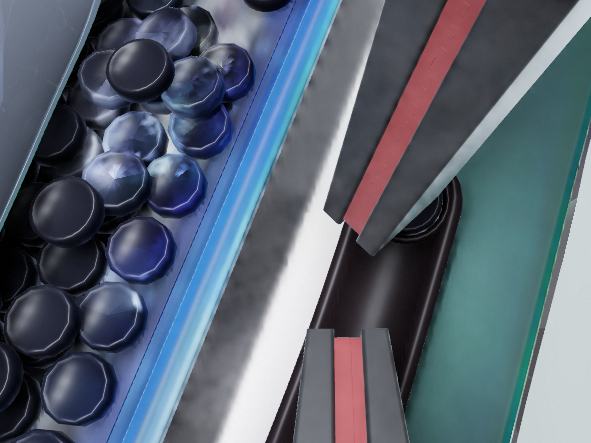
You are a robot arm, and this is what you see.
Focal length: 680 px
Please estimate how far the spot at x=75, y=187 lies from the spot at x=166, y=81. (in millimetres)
Approximately 34 mm.

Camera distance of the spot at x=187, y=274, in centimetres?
I'd say 16.7 cm.

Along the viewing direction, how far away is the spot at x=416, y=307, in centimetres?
Estimated at 15.3 cm.

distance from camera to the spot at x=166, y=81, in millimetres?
That's 170 mm.

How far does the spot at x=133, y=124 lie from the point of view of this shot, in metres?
Approximately 0.178 m.

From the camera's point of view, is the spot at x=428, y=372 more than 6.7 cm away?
Yes

